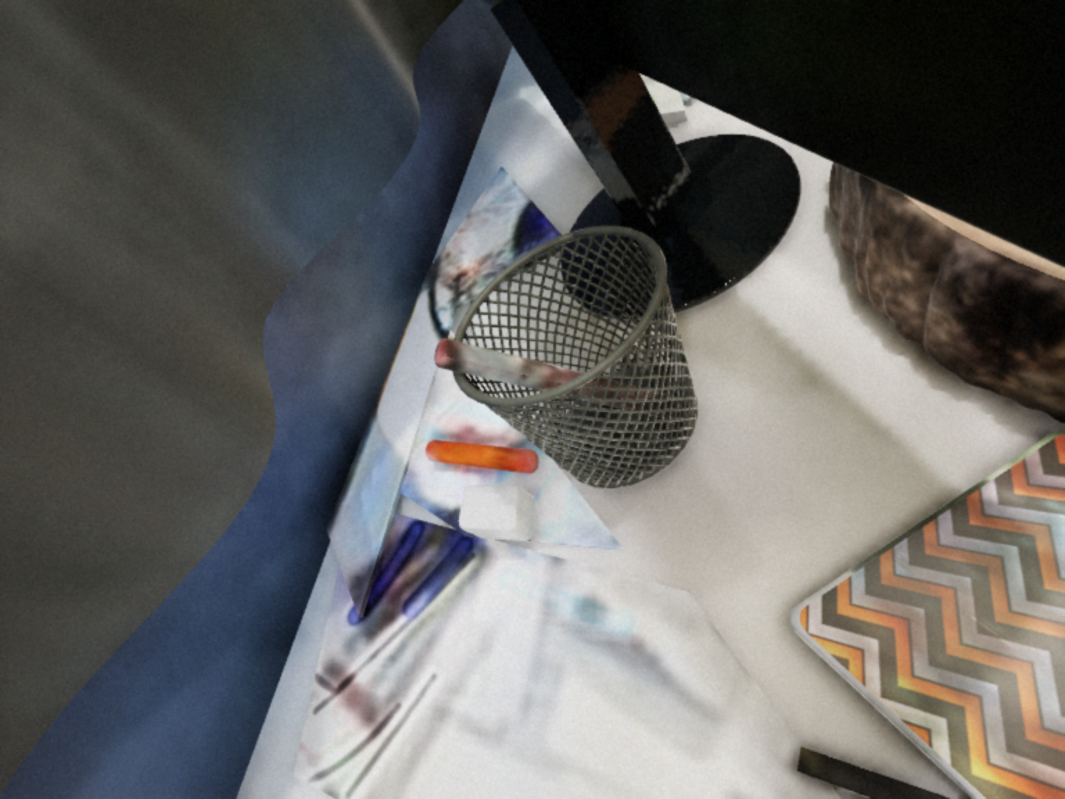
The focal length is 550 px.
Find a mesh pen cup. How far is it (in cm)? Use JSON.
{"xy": [653, 440], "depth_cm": 25.9}
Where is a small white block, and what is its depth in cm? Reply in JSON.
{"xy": [491, 504], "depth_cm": 28.4}
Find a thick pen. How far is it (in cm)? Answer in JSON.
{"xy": [484, 362], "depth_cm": 23.6}
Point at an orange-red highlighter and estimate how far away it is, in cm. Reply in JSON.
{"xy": [512, 461], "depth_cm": 30.9}
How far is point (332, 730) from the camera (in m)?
0.284
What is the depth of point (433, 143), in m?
0.527
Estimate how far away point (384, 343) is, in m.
0.437
